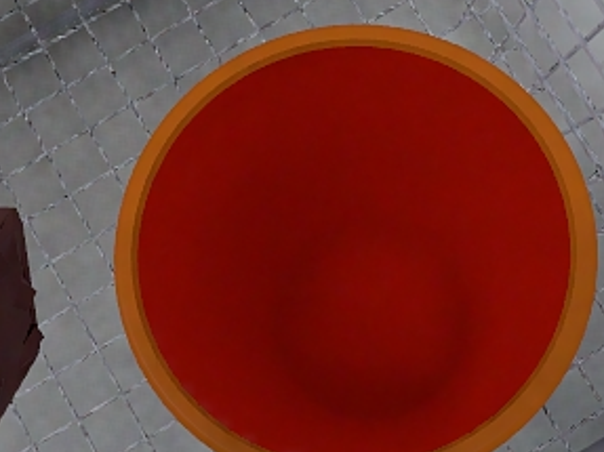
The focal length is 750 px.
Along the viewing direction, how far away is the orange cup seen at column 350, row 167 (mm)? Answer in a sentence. The depth is 164 millimeters.
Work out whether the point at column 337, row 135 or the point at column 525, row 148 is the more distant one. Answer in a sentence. It would be the point at column 337, row 135.
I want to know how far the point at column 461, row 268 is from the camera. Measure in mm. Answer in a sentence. The camera is 178 millimeters from the point at column 461, row 268.
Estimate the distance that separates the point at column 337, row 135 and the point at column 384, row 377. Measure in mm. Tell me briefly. Around 65 millimeters.
